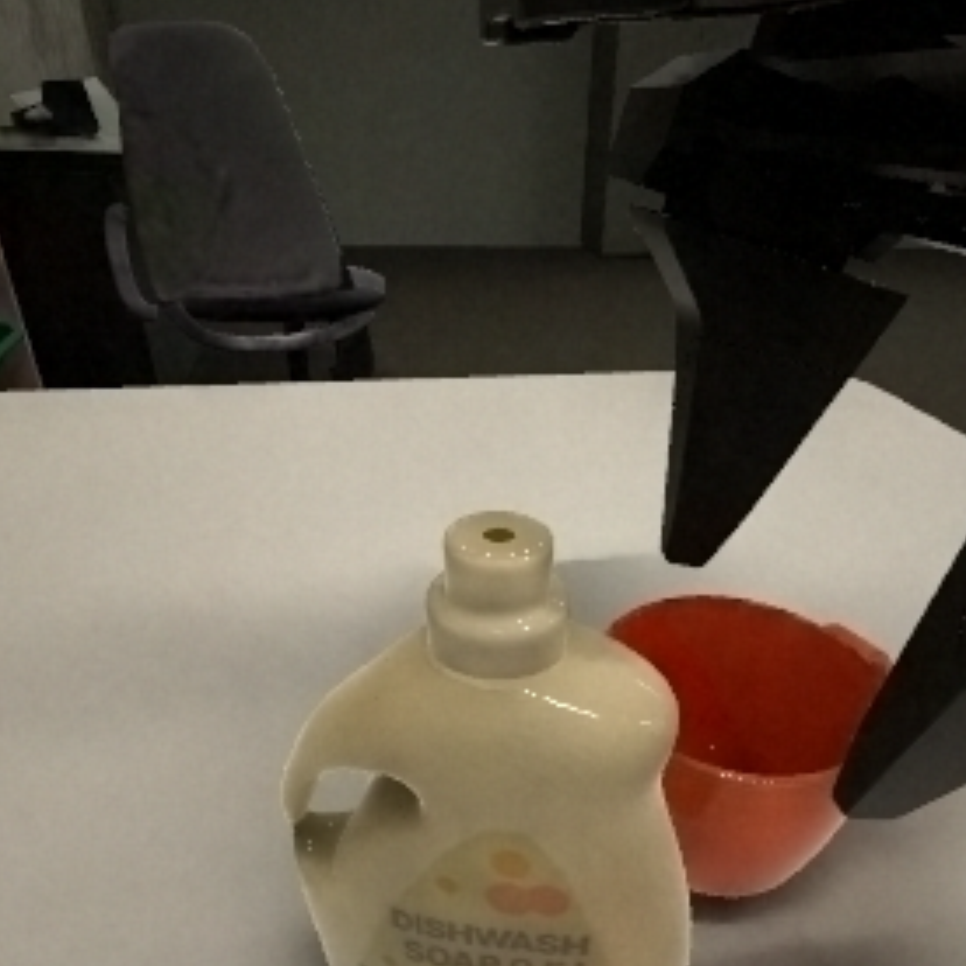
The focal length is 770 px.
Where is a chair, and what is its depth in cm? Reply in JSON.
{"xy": [264, 201], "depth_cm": 146.4}
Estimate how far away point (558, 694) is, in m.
0.092
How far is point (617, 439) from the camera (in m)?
0.373
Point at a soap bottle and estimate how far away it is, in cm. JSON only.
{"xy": [439, 922], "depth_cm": 10.9}
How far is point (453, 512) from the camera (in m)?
0.300
